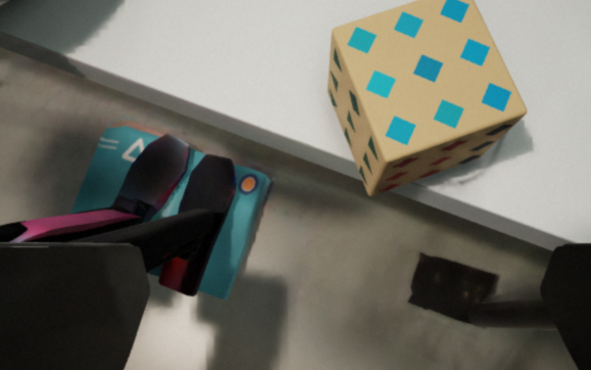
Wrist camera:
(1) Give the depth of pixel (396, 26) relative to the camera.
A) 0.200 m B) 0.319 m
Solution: A
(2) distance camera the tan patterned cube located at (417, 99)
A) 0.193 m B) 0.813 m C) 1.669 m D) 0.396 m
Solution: A
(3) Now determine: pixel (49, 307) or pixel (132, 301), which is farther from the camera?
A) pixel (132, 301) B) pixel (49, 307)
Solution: A
